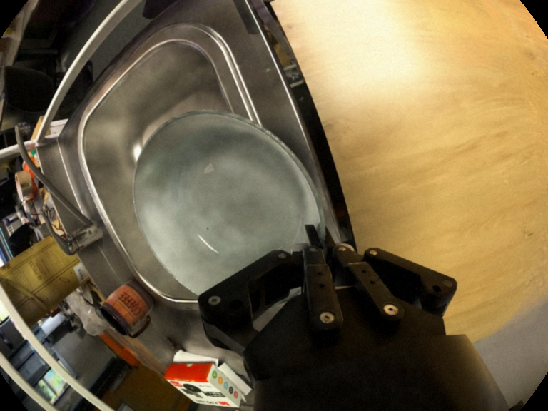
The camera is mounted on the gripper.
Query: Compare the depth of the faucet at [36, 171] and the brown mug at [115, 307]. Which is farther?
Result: the brown mug
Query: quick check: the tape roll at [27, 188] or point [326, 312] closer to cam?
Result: point [326, 312]
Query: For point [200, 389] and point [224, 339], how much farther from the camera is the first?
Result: 34.1 cm
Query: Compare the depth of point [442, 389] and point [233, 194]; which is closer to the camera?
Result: point [442, 389]
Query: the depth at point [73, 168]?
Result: 35.1 cm
